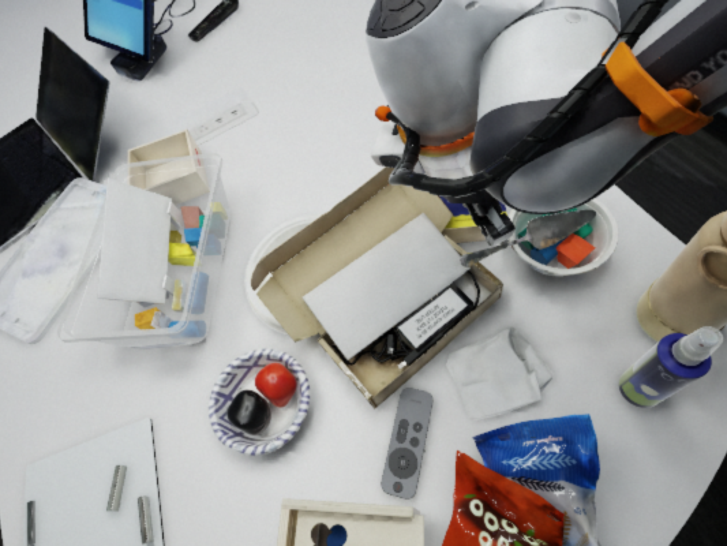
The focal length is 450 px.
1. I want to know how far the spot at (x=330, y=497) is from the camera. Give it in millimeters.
About 605 mm.
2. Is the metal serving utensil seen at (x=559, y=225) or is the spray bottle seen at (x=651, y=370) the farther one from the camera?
The metal serving utensil.
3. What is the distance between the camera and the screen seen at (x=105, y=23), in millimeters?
About 1108 mm.
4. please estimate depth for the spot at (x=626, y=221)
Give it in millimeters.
About 737 mm.
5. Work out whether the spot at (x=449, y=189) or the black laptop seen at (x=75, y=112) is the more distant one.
The black laptop seen at (x=75, y=112).
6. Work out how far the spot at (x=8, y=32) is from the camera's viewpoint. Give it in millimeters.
About 1391 mm.
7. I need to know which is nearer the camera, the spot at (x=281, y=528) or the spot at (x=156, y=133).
The spot at (x=281, y=528).
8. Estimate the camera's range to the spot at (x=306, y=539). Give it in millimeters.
About 470 mm.
